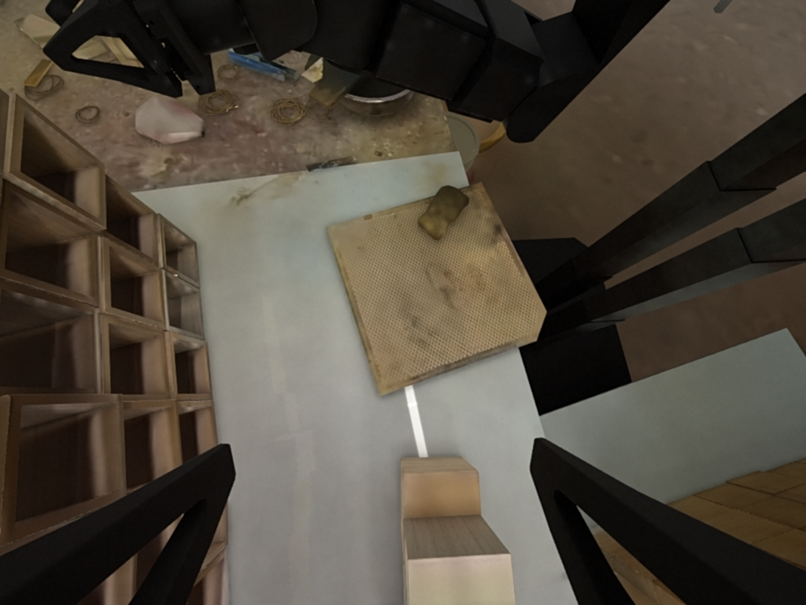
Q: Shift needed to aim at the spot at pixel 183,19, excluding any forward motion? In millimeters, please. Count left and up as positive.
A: (+149, +211)
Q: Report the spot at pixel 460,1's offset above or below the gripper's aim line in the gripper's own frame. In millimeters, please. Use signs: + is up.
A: +267
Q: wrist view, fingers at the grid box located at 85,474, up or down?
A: down
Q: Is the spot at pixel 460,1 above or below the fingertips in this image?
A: above
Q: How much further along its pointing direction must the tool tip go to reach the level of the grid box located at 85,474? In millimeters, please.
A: 124
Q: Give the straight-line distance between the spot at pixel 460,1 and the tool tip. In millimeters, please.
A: 392
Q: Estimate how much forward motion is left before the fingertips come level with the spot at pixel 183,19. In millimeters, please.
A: 200
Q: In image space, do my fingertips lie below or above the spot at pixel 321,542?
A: above
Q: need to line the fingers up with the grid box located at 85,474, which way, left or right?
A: left
